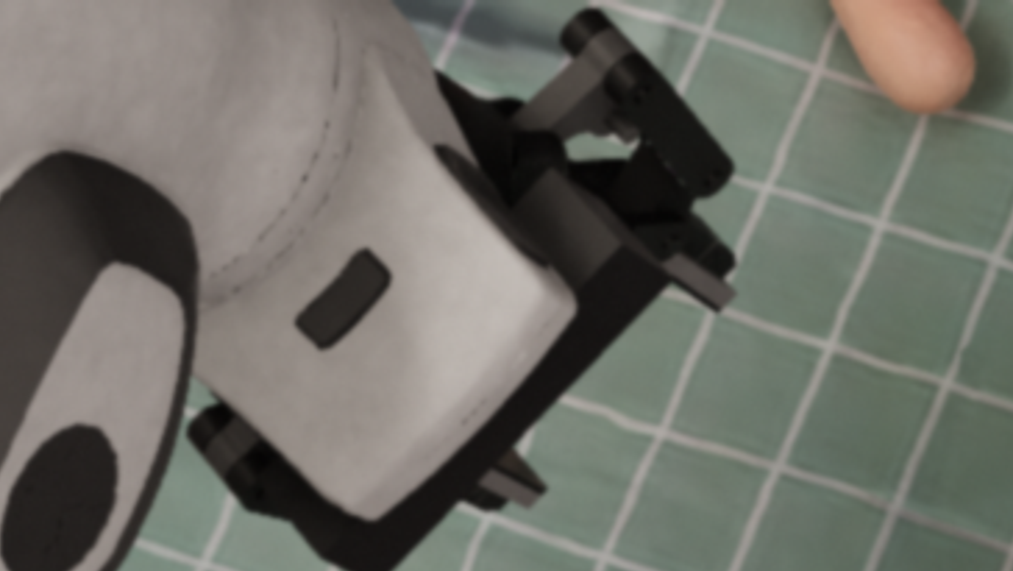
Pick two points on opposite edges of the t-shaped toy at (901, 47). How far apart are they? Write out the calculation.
Actual size ≈ 3.2 cm
Edge pixels: (865, 66), (957, 20)
Size in the image = √((957 - 865)² + (66 - 20)²) = 103 px
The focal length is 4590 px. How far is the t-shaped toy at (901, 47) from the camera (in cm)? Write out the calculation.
Depth = focal length × actual size / size in the image = 4590 × 3.2 / 103 = 142.6 cm
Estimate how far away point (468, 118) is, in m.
0.99
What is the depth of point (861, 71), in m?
1.50
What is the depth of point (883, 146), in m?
1.49
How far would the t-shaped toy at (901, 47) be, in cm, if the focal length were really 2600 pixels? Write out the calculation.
Depth = focal length × actual size / size in the image = 2600 × 3.2 / 103 = 80.8 cm
